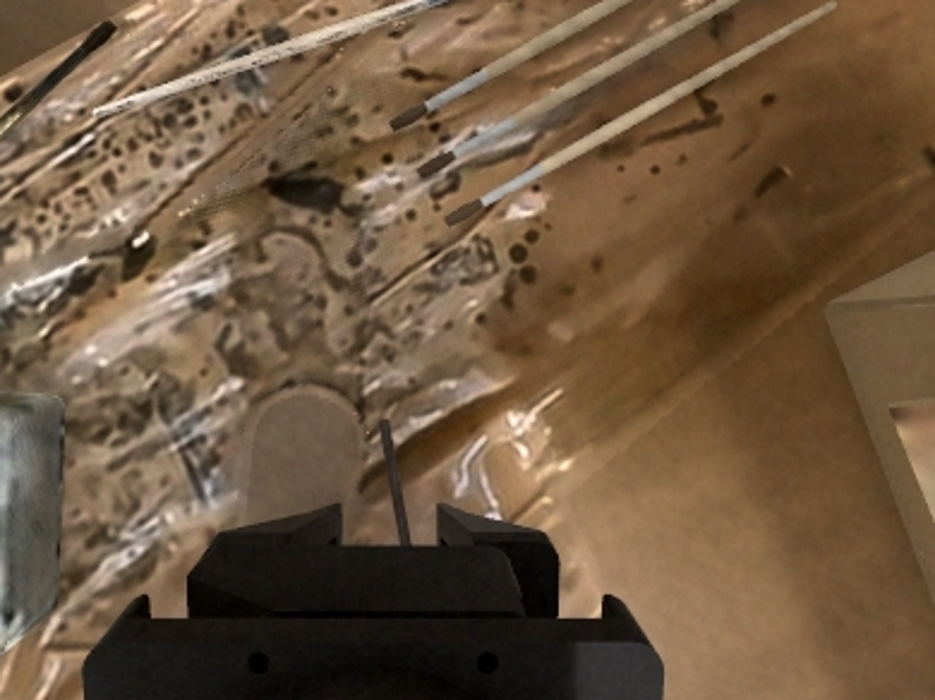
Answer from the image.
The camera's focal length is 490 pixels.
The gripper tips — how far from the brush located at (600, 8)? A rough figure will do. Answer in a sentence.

The straight-line distance between the gripper tips and the brush located at (600, 8) is 0.22m.

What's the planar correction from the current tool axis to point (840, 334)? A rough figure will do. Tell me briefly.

Move 0.17m right and 0.07m up.

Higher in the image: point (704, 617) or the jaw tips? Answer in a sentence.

In the image, the jaw tips appear higher than point (704, 617).

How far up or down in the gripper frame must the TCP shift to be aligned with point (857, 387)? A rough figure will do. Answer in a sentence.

In the gripper's frame, point (857, 387) sits relative to its pointing line, up or down, at 0.05m up.

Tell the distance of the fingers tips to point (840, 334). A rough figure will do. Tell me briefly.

The distance separating point (840, 334) from the fingertips is 0.19m.

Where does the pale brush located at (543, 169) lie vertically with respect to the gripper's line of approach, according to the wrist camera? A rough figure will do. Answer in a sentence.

In the end effector frame, the vertical misalignment between the approach axis and the pale brush located at (543, 169) is 0.14m up.

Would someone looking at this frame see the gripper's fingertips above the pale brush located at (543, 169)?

No.

